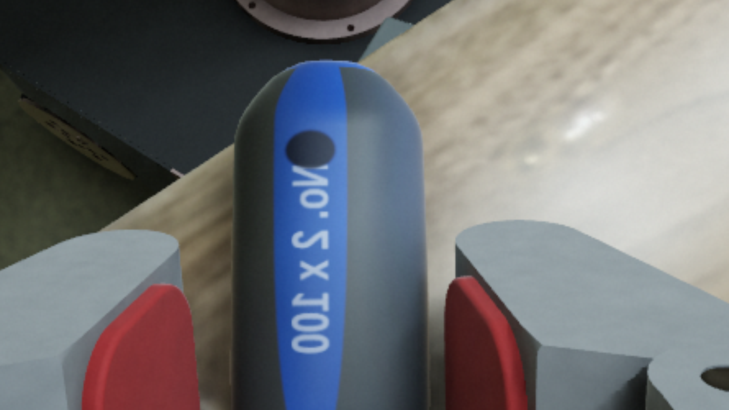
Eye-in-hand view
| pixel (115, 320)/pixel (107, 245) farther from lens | pixel (107, 245) |
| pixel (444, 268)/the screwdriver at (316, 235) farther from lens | pixel (444, 268) |
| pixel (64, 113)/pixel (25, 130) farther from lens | pixel (25, 130) |
